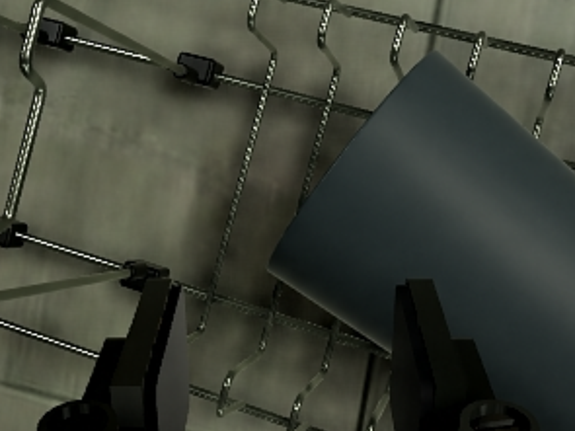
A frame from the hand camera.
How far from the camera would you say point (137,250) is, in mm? 356 millimeters
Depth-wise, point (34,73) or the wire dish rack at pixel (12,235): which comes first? point (34,73)
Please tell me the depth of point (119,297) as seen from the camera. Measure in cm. 35.8 centimeters
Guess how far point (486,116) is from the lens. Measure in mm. 242 millimeters
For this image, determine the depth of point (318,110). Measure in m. 0.337 meters
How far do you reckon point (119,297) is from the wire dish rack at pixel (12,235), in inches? 2.0 inches
